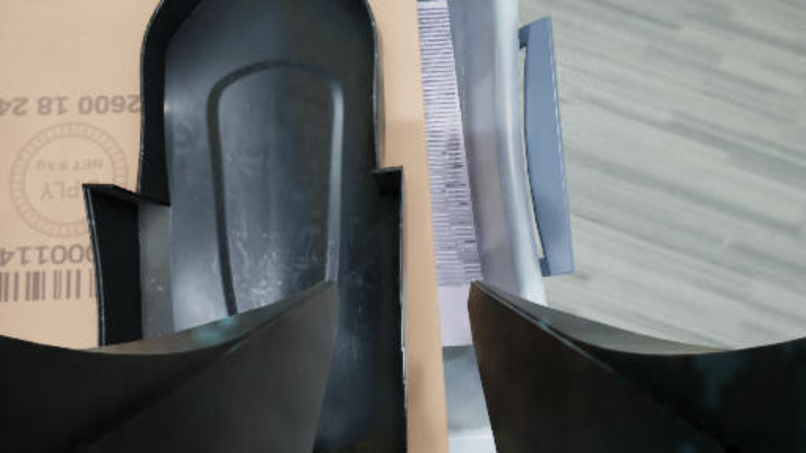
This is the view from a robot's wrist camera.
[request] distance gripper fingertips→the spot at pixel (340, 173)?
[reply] approx 12 centimeters
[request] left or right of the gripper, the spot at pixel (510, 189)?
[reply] Going by the photo, right.
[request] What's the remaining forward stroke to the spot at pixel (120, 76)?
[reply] Around 16 centimeters forward.
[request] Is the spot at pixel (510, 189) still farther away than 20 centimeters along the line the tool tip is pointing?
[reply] No
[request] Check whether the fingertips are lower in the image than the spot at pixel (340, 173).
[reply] Yes.
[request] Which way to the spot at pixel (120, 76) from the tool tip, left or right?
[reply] Looks like left.
